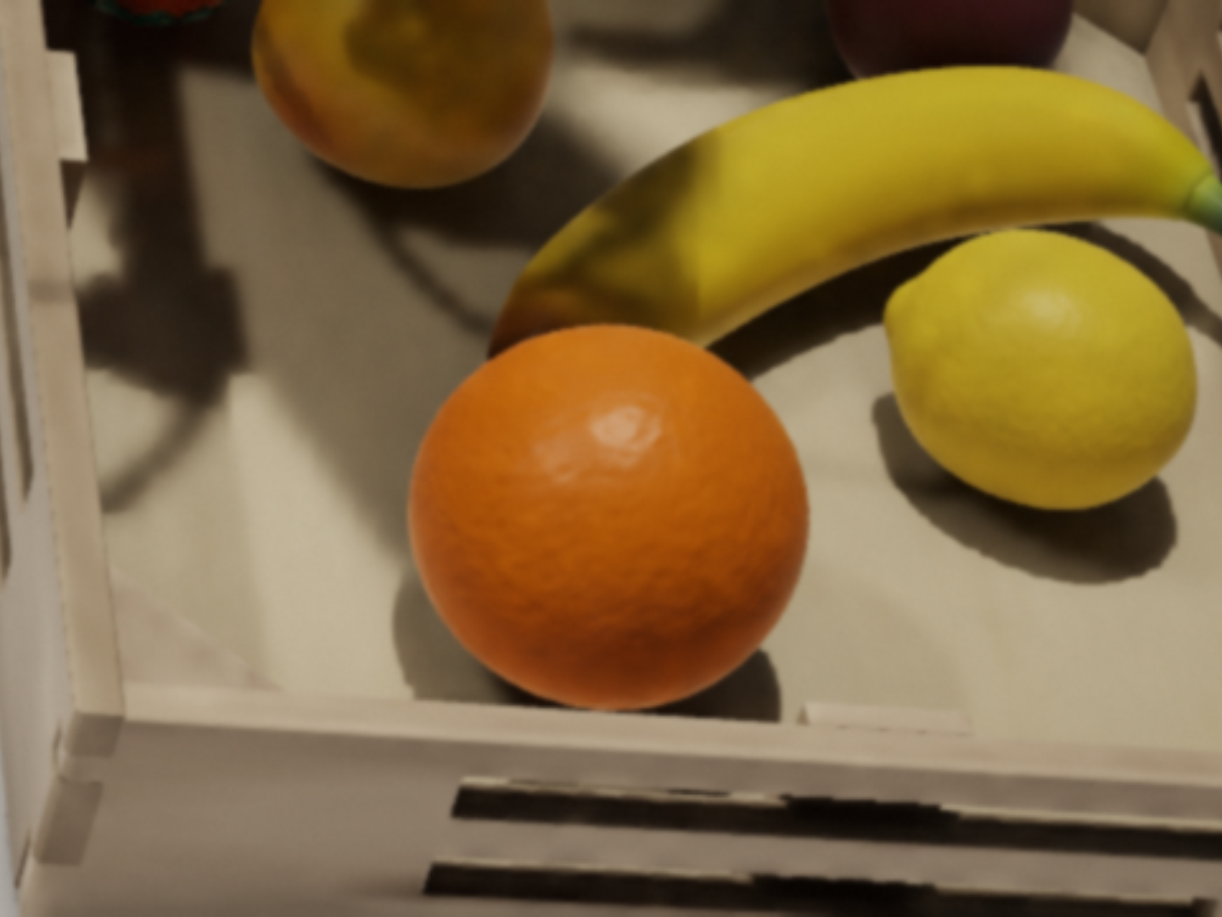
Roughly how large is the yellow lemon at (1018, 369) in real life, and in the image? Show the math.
Actual span ≈ 5.9 cm
Edges: (891, 369), (1195, 369)
Apparent span = 1195 − 891 = 304 px
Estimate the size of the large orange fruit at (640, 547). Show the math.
Actual span ≈ 7.1 cm
Edges: (469, 377), (749, 656)
Apparent span = √((749 − 469)² + (656 − 377)²) = 395 px
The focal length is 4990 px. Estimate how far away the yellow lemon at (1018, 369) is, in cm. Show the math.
Distance from the camera = focal length × actual span ÷ apparent span = 4990 × 5.9 ÷ 304 = 96.8 cm
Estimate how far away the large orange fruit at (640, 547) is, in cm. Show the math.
Distance from the camera = focal length × actual span ÷ apparent span = 4990 × 7.1 ÷ 395 = 89.7 cm
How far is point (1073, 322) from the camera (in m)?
0.957
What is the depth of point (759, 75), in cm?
106.7
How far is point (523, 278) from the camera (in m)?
0.953
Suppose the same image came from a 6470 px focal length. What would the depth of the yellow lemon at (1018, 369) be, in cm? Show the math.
Distance from the camera = focal length × actual span ÷ apparent span = 6470 × 5.9 ÷ 304 = 125.6 cm
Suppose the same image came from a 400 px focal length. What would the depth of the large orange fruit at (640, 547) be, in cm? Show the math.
Distance from the camera = focal length × actual span ÷ apparent span = 400 × 7.1 ÷ 395 = 7.2 cm
